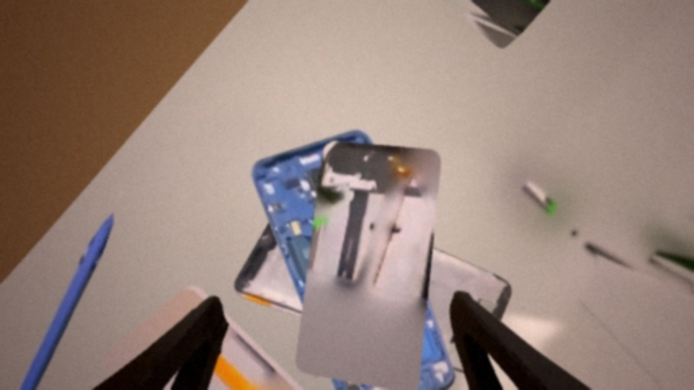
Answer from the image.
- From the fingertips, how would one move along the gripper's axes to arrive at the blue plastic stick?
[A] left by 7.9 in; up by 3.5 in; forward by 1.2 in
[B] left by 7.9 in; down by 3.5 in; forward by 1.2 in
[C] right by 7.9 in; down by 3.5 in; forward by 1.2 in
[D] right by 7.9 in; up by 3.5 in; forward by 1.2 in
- B
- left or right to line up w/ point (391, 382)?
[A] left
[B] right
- B
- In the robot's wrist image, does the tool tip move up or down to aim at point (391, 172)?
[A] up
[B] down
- A
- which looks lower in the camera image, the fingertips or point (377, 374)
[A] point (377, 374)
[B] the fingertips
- A
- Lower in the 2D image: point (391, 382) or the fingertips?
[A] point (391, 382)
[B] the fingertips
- A
